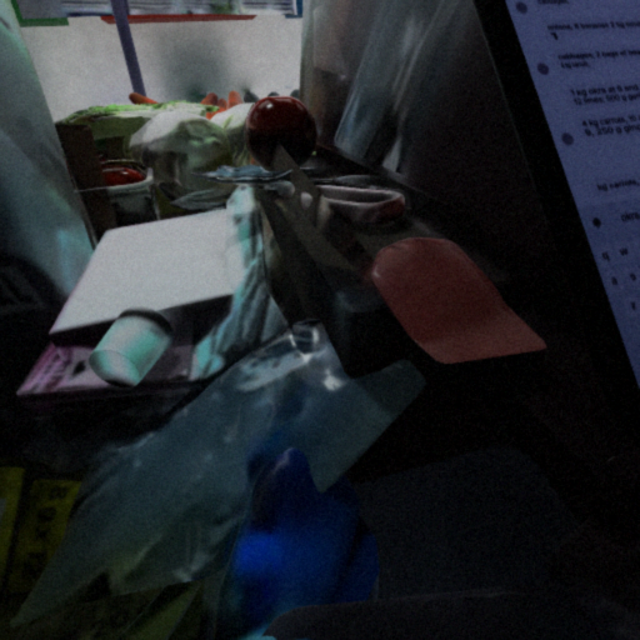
**Quick one: depth of the translucent plastic bag seen at (170, 530)? Report lengths in cm. Format: JSON**
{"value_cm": 16.3}

**Quick one: depth of pixel (219, 581)? Report lengths in cm. Format: JSON**
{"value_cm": 20.9}

**Quick one: depth of pixel (489, 566)? Report lengths in cm. Format: JSON**
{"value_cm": 30.0}

**Quick one: depth of pixel (214, 525)? Report lengths in cm. Format: JSON**
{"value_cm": 16.1}

**Quick one: depth of pixel (534, 568)? Report lengths in cm. Format: JSON**
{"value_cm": 24.6}

**Quick one: depth of pixel (154, 134)? Report lengths in cm. Format: JSON**
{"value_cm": 44.1}

